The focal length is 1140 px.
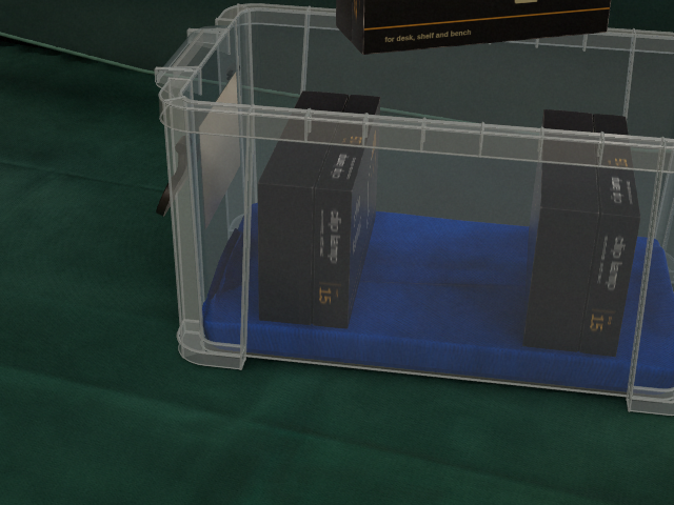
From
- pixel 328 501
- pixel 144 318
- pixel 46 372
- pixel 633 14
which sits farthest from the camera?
pixel 633 14

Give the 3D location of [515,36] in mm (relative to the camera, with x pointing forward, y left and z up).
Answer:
(613, -96, 117)

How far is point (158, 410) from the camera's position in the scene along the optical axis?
0.62m

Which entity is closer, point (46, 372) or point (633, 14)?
point (46, 372)

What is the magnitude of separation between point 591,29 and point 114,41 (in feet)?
1.92

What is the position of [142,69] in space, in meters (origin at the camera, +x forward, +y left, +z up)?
(1.075, 0.184, 0.173)

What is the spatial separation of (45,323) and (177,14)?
462 mm

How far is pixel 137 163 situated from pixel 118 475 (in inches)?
14.83

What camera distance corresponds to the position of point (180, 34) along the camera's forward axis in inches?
42.05

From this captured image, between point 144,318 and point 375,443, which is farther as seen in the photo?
point 144,318

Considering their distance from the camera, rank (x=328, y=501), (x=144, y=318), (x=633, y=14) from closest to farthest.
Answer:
(x=328, y=501)
(x=144, y=318)
(x=633, y=14)

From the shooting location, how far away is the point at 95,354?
666mm

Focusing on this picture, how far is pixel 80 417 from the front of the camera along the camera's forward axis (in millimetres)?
614

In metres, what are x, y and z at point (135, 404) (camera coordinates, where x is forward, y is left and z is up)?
(0.625, 0.111, -0.084)

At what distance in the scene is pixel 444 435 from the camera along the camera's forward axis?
1.997 ft

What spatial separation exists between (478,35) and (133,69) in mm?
545

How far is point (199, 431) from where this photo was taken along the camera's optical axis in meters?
0.60

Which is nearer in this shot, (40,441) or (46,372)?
(40,441)

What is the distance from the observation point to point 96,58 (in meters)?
1.09

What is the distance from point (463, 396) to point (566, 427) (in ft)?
0.20

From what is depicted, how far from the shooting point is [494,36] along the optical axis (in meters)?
0.61

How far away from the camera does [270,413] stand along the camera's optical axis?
2.037 feet

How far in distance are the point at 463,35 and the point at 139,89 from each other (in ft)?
1.65
